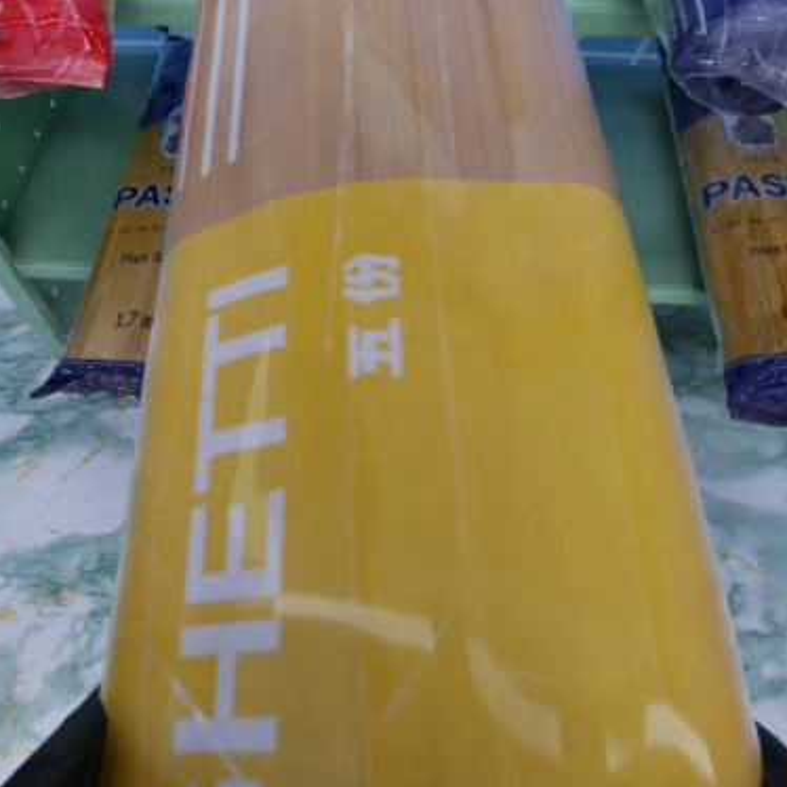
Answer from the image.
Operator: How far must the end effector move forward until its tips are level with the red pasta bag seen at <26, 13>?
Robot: 0.147 metres
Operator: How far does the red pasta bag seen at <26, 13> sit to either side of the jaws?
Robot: 0.099 metres left
